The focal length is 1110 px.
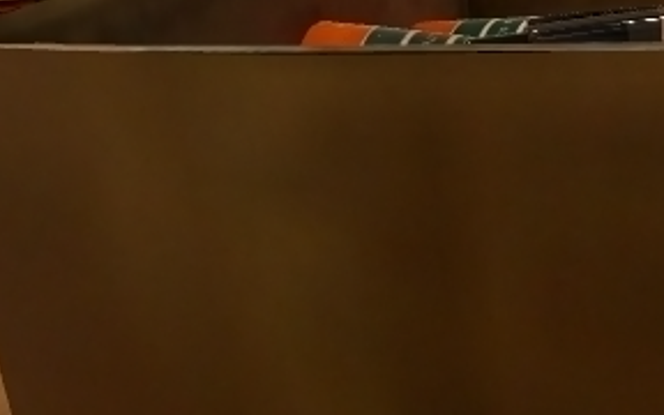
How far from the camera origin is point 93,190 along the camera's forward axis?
178mm

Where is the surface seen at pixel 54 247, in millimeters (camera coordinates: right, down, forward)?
(-48, 7, 191)

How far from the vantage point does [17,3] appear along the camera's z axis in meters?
0.60

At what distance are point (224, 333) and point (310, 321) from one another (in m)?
0.02

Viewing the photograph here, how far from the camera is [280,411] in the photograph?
0.17m

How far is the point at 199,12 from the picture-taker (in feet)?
0.84

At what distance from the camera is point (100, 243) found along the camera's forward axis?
7.16 inches

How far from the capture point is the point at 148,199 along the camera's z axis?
170mm

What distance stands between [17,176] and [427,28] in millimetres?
149

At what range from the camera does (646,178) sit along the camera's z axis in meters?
0.12

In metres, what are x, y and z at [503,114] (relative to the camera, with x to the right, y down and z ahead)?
(0.019, -0.011, 0.127)

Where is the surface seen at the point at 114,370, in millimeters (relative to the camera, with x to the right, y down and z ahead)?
(-38, 28, 193)

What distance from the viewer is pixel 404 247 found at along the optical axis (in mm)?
143

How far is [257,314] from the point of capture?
0.16m
